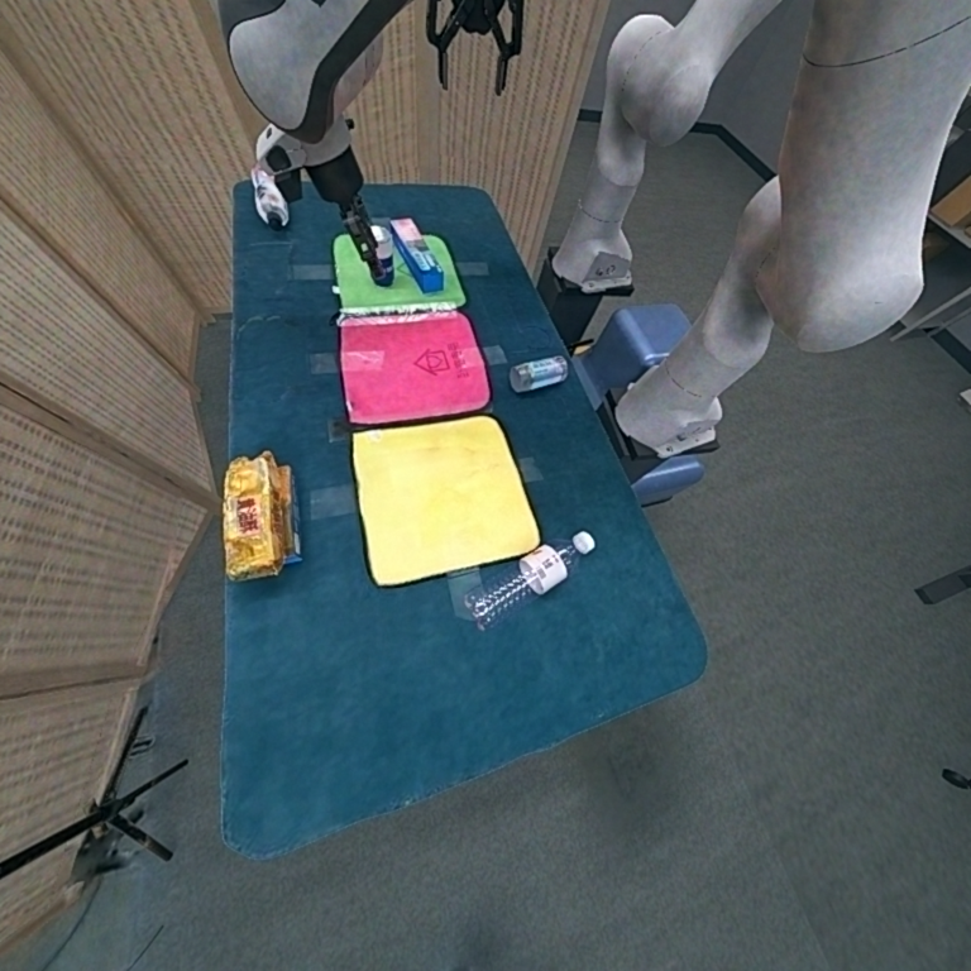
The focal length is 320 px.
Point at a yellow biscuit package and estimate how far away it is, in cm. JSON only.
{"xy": [245, 524], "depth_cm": 42.0}
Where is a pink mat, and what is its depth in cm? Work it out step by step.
Location: (402, 357)
Edge pixels: (340, 376), (504, 356)
Apparent span = √((504 − 340)² + (376 − 356)²) = 165 px
Actual span ≈ 34.8 cm
Distance from the camera = focal length × actual span ÷ apparent span = 320 × 34.8 ÷ 165 = 67.5 cm
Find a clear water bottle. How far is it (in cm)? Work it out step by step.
Location: (549, 564)
Edge pixels: (517, 562), (538, 596)
Apparent span = √((538 − 517)² + (596 − 562)²) = 40 px
Actual span ≈ 5.8 cm
Distance from the camera = focal length × actual span ÷ apparent span = 320 × 5.8 ÷ 40 = 46.4 cm
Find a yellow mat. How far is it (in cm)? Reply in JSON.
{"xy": [468, 482], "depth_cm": 57.5}
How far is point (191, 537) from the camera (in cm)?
105.9
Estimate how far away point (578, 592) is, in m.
0.527
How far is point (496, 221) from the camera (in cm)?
93.6
